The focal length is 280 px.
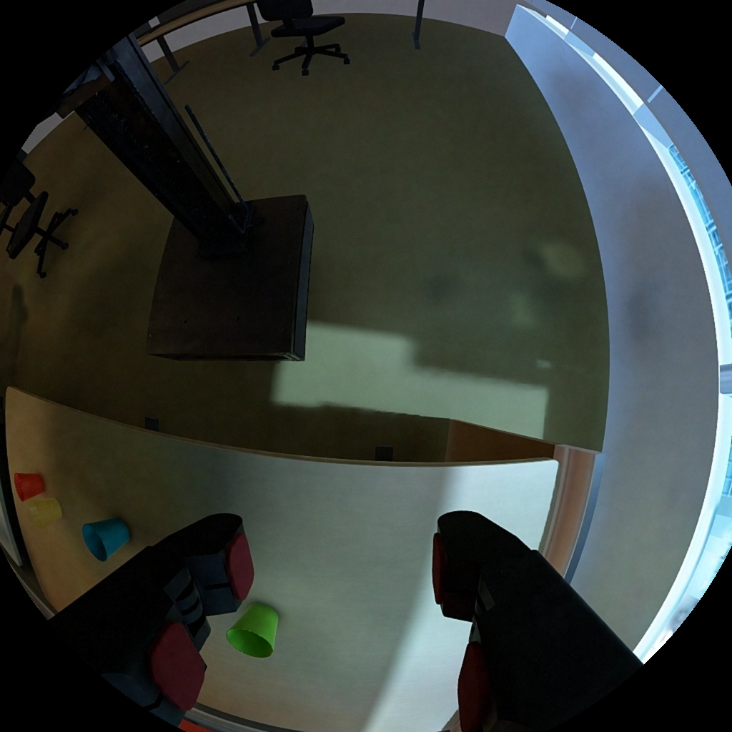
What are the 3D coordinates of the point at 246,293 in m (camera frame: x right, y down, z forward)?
(-0.337, -0.205, 0.730)

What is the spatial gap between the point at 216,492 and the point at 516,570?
1.369 ft

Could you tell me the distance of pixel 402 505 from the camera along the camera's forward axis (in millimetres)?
358

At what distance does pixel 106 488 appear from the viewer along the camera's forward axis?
34.7 cm

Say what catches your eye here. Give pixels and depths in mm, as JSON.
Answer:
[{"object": "teal plastic cup", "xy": [108, 530], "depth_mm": 287}, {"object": "green plastic cup", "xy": [255, 640], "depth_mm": 279}]

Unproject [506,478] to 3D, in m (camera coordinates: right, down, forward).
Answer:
(0.211, 0.169, 0.363)

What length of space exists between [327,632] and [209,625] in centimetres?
43.0

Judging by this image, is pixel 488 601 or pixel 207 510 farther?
pixel 207 510

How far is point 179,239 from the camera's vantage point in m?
0.750

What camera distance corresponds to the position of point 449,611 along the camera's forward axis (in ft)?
0.291

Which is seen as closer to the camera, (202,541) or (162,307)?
(202,541)

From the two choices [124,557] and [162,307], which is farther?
[162,307]

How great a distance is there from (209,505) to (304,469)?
176 millimetres

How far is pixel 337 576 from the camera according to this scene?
13.55 inches

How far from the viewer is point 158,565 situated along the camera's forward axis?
0.071 metres

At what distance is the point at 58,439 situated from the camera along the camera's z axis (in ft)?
1.156

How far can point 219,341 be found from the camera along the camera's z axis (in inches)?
28.14

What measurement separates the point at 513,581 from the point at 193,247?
3.371ft
